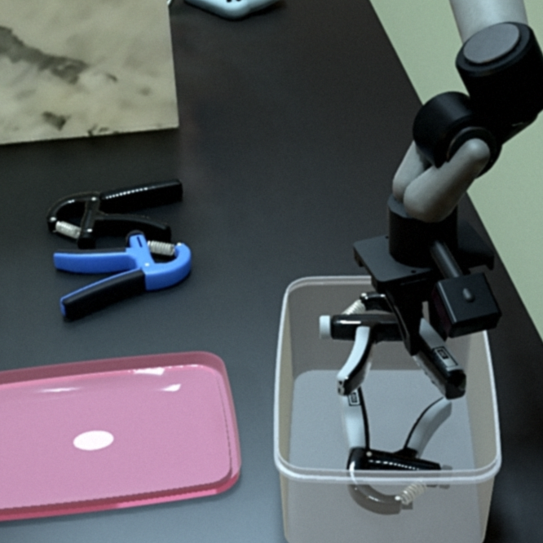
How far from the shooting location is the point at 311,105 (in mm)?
1749

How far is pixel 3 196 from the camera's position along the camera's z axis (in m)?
1.58

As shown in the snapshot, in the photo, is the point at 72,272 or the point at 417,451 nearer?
the point at 417,451

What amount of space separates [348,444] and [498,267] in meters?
0.35

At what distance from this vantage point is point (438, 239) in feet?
3.46

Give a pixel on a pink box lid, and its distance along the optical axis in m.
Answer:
(103, 408), 1.271 m

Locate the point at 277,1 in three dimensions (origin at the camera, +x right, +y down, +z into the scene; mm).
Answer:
(9, -407, 2015)

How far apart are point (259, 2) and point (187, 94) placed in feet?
0.86

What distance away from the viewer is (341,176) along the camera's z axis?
160.4 cm

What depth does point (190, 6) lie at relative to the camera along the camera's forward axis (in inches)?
78.90

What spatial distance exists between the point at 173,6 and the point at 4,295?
2.398 feet

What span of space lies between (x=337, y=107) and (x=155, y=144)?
249 mm

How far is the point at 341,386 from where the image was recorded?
108.8 cm

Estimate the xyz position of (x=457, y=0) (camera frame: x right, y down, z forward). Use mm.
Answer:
(153, -223, 1094)

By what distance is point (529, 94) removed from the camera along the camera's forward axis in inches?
39.53

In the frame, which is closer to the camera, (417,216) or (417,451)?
(417,216)

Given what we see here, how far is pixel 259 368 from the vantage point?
1.32 metres

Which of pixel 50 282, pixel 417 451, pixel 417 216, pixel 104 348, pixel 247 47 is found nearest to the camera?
pixel 417 216
